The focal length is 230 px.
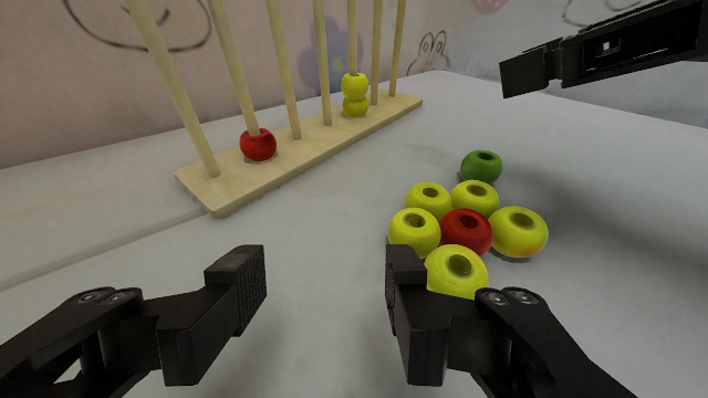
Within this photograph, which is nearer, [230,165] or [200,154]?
[200,154]

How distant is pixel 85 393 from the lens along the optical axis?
4.0 cm

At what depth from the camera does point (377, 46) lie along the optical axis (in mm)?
243

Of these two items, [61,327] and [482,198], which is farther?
[482,198]

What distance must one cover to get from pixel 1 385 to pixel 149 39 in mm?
148

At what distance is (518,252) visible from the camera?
0.395 feet

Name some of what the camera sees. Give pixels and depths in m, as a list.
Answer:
- yellow bead [355, 85]: 0.229 m
- wooden bead post stand [209, 184]: 0.167 m

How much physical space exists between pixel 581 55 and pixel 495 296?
4.09 inches

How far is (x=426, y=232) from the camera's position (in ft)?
0.384

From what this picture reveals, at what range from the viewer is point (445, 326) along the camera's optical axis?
4.2 centimetres

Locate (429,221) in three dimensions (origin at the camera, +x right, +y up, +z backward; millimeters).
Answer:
(40, -12, -123)

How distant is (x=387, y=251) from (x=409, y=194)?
8.1cm

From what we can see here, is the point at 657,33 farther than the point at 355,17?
No

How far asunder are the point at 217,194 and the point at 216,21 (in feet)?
0.340

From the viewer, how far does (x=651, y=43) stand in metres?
0.086

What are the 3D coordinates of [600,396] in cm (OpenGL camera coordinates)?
(2.8, -2.2, -2.6)

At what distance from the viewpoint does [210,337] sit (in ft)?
0.153

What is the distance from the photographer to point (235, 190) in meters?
0.161
